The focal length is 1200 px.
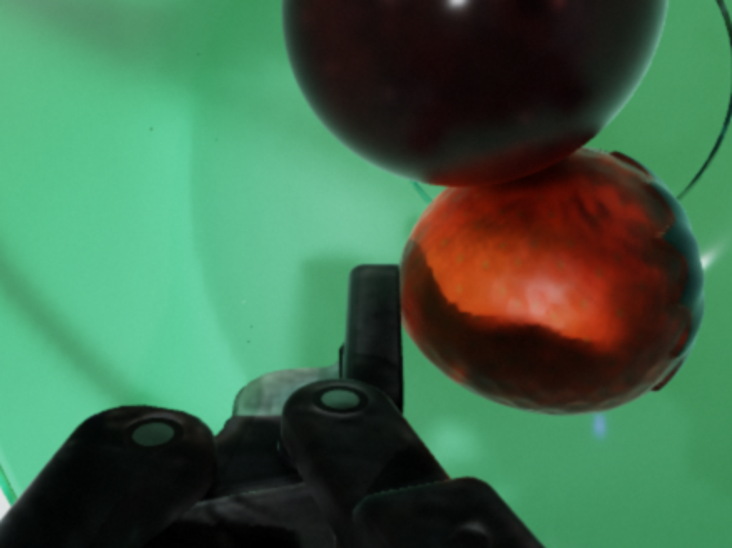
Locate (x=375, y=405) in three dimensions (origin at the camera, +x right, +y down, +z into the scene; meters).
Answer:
(0.001, 0.013, 0.123)

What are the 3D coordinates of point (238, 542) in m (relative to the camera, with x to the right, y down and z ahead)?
(-0.013, 0.027, 0.120)

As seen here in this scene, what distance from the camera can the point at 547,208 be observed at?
0.561ft

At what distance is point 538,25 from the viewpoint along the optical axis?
14.5cm

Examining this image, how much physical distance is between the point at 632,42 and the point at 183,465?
0.080 metres

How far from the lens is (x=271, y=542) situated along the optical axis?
0.398ft

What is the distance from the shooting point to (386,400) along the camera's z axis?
4.92 inches

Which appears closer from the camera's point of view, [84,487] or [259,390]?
[84,487]

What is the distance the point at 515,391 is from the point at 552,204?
28mm

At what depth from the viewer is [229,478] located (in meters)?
0.122

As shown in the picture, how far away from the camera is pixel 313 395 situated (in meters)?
0.124

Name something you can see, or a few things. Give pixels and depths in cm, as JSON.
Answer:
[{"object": "small red toy", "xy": [574, 284], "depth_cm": 16.8}]

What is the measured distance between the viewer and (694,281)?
17.7 centimetres

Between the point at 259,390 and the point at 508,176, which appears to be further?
the point at 508,176

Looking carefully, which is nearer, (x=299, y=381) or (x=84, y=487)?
(x=84, y=487)

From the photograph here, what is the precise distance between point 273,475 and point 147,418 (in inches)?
0.55

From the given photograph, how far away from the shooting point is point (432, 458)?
11.5 centimetres
